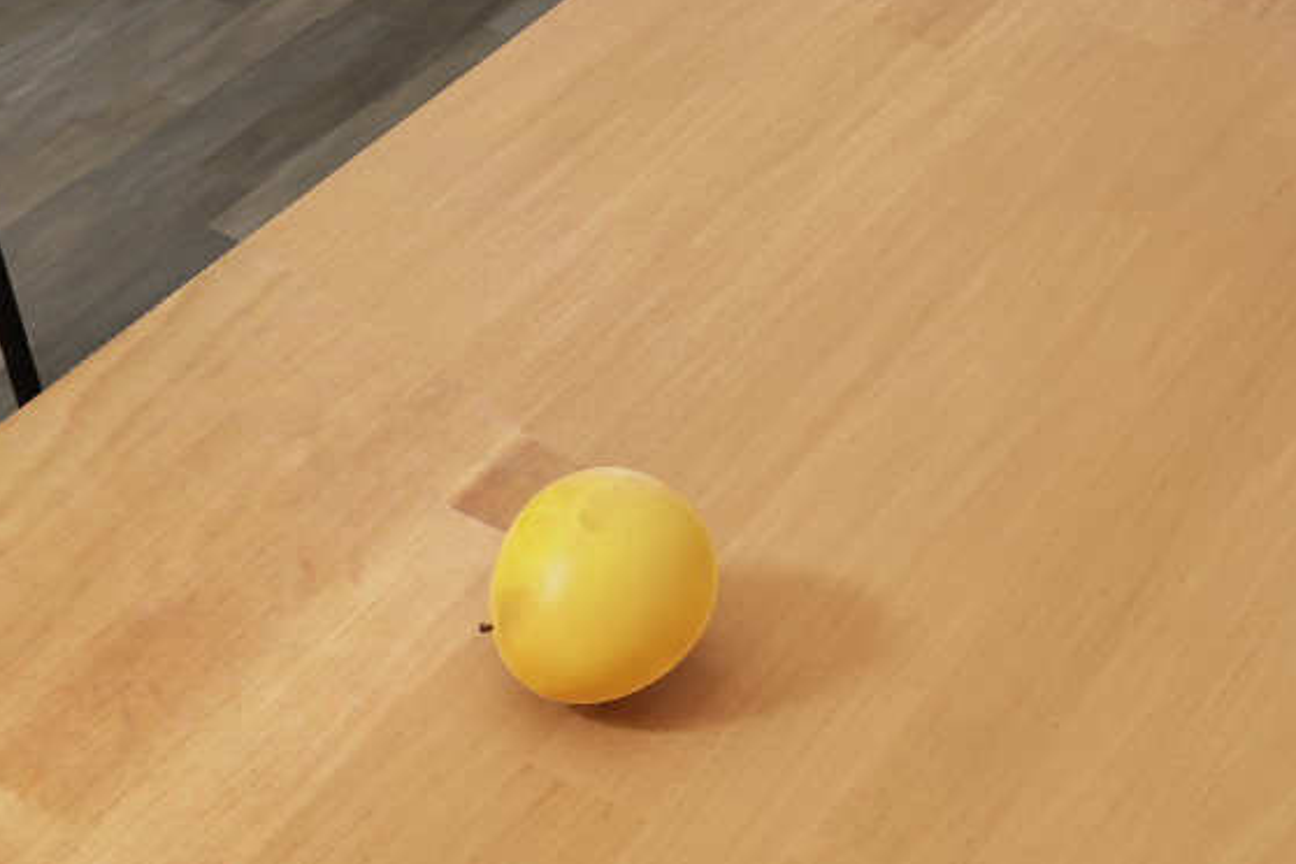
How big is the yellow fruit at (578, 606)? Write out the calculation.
Physical span: about 8.2 cm
Edge pixels: (513, 673), (684, 501)
Span in pixels = sqrt((684 - 513)^2 + (673 - 501)^2) = 243 px
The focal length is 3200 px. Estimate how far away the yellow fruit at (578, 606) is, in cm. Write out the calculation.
Distance from the camera = focal length * physical span / span in pixels = 3200 * 8.2 / 243 = 108.0 cm
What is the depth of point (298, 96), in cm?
314.1
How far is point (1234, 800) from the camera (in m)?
1.094
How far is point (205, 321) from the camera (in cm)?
126.2
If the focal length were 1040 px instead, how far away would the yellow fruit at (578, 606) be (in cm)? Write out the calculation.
Distance from the camera = focal length * physical span / span in pixels = 1040 * 8.2 / 243 = 35.1 cm
